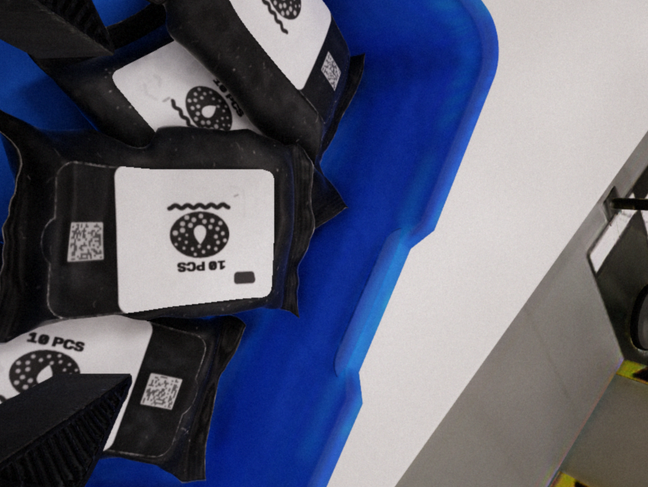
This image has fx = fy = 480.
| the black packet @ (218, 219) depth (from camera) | 0.198m |
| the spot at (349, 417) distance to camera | 0.221m |
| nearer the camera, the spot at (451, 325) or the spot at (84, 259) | the spot at (84, 259) |
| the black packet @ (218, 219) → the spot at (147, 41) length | 0.083m |
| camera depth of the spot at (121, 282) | 0.182m |
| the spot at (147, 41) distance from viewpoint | 0.208m |
